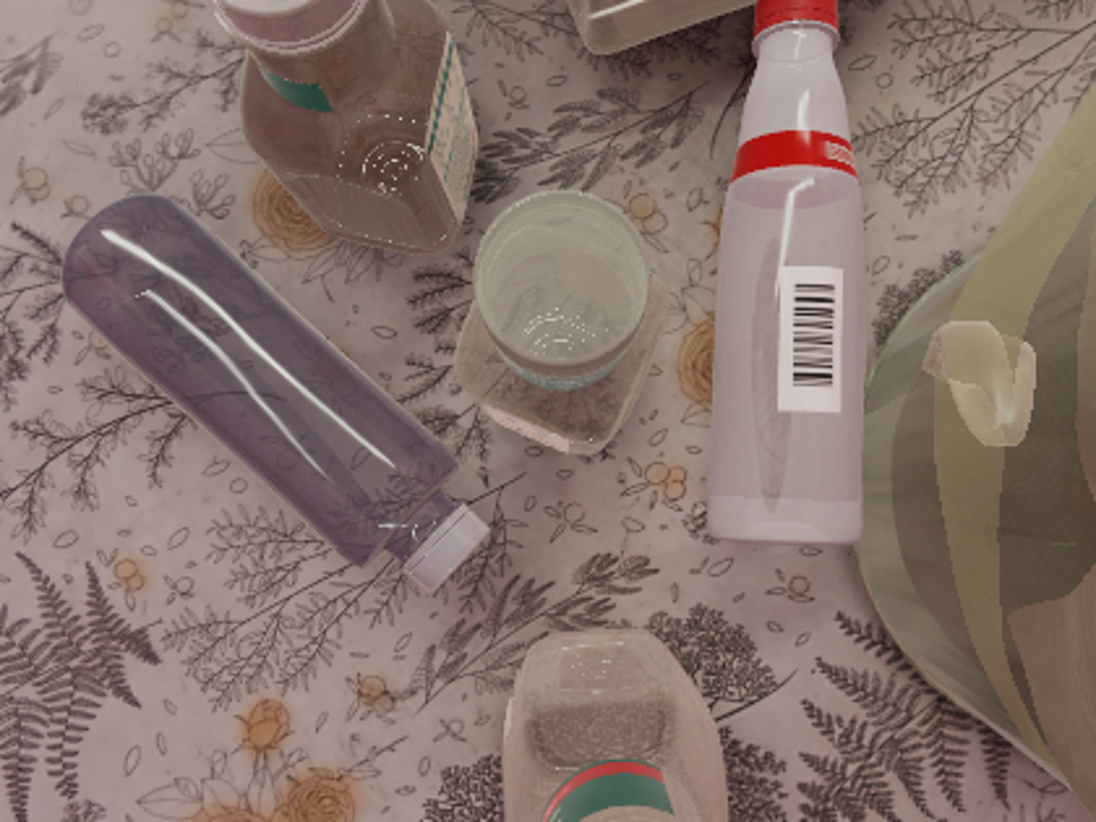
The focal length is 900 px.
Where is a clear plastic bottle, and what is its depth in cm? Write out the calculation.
Position in the image: (624, 739)
Endpoints: (504, 781), (722, 759)
Apparent size = sqrt((722 - 504)^2 + (781 - 759)^2) = 219 px
Physical size: about 5.7 cm
Distance = focal length * physical size / apparent size = 900 * 5.7 / 219 = 23.4 cm
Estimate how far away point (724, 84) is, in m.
0.37
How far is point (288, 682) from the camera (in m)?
0.36
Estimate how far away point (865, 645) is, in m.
0.36
